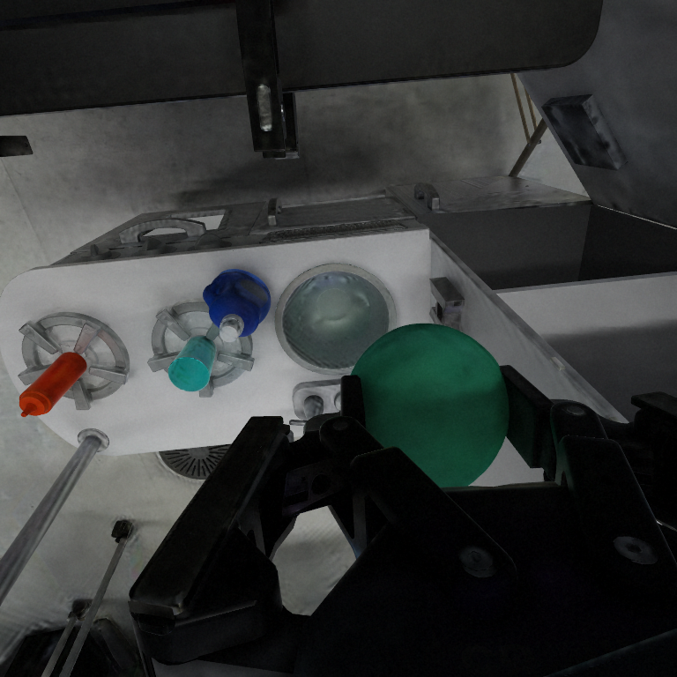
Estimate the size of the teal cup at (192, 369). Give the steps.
True size ≈ 7.7 cm
Edge pixels: (178, 388), (213, 342)
Size in the image = sqrt((213 - 178)^2 + (388 - 342)^2) = 58 px
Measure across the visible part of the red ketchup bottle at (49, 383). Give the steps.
True size ≈ 3.5 cm
Edge pixels: (40, 375), (62, 396)
Size in the image = sqrt((62 - 40)^2 + (396 - 375)^2) = 30 px
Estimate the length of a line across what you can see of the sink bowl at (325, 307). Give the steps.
True size ≈ 16.2 cm
Edge pixels: (290, 357), (372, 275)
Size in the image = sqrt((372 - 290)^2 + (357 - 275)^2) = 116 px
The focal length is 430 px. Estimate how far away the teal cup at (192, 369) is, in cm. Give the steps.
Distance = focal length * true size / size in the image = 430 * 7.7 / 58 = 57.1 cm
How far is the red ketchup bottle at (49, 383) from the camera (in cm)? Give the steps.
Distance = focal length * true size / size in the image = 430 * 3.5 / 30 = 50.2 cm
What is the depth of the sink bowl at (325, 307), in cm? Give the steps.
Distance = focal length * true size / size in the image = 430 * 16.2 / 116 = 60.1 cm
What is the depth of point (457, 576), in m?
0.066
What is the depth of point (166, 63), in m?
0.224
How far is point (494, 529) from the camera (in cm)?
8.3
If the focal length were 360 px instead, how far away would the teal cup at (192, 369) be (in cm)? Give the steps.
Distance = focal length * true size / size in the image = 360 * 7.7 / 58 = 47.8 cm
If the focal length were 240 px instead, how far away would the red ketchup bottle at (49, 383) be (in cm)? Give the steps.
Distance = focal length * true size / size in the image = 240 * 3.5 / 30 = 28.0 cm
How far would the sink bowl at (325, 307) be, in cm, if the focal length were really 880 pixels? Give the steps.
Distance = focal length * true size / size in the image = 880 * 16.2 / 116 = 122.9 cm
